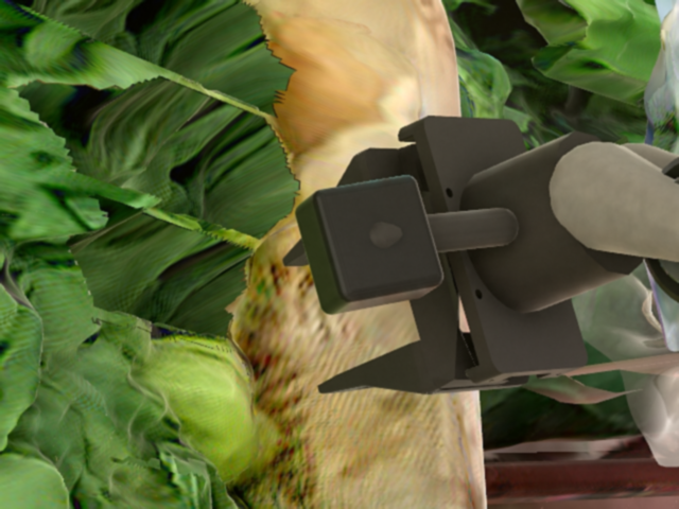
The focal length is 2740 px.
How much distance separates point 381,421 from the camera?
1156 millimetres

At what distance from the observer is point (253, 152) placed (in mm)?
1224

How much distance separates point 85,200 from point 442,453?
17.9cm

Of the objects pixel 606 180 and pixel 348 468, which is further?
pixel 348 468

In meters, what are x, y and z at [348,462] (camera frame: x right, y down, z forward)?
(0.004, 0.088, 1.163)

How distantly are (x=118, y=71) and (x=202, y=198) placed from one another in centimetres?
10.5

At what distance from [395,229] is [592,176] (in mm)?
75

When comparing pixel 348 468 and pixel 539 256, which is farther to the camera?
pixel 348 468

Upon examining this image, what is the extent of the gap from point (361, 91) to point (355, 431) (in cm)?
15.2

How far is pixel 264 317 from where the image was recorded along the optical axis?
1.222 metres

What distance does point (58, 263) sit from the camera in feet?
3.671

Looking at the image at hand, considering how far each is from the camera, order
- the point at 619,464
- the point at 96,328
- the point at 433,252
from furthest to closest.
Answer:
the point at 619,464 > the point at 96,328 > the point at 433,252

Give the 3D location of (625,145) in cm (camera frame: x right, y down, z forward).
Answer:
(10.6, -4.0, 101.8)

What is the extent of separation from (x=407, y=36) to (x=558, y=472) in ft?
0.884

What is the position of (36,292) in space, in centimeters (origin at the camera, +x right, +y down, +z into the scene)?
(-12.3, 1.5, 111.0)

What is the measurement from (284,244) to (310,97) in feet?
0.219

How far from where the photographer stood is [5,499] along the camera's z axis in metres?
1.041

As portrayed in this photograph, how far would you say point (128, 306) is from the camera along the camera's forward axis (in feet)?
4.011

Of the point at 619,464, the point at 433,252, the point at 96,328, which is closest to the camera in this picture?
the point at 433,252

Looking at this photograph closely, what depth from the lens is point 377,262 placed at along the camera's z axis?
0.962 m

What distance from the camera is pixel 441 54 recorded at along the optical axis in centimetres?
120.5

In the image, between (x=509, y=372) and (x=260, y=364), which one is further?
(x=260, y=364)

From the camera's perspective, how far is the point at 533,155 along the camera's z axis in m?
1.017
